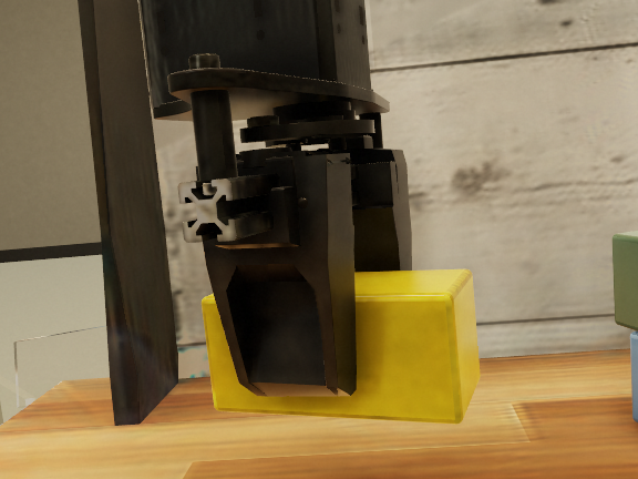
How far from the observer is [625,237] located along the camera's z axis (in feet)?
0.619

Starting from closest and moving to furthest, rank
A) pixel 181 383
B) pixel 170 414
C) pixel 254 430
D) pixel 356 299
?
pixel 356 299
pixel 254 430
pixel 170 414
pixel 181 383

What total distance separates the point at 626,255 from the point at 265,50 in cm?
12.5

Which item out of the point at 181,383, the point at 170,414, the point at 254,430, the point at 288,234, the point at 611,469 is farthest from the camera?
the point at 181,383

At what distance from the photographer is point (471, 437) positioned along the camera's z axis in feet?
0.645

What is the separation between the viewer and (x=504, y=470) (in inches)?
6.89

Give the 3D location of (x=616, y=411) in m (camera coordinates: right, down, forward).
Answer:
(0.096, 0.056, 0.203)

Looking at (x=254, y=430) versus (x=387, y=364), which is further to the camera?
(x=254, y=430)

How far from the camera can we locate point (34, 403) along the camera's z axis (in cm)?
26.9

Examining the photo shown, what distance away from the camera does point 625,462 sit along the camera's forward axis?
0.172 meters

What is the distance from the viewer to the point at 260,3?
0.440 ft

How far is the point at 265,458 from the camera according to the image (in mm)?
198

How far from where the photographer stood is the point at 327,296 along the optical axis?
123mm

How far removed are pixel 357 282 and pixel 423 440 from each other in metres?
0.074

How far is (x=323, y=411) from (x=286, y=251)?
0.043 m

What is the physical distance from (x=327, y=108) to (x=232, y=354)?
0.057 meters

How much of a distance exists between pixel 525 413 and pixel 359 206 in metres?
0.099

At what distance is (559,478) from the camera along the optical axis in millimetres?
168

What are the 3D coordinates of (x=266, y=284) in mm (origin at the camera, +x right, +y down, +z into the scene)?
(-11, 10, 137)

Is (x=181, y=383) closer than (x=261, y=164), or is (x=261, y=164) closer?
(x=261, y=164)

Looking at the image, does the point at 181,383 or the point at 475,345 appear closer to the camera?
the point at 475,345

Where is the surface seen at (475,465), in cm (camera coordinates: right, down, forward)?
(4.4, 6.4, 18.0)
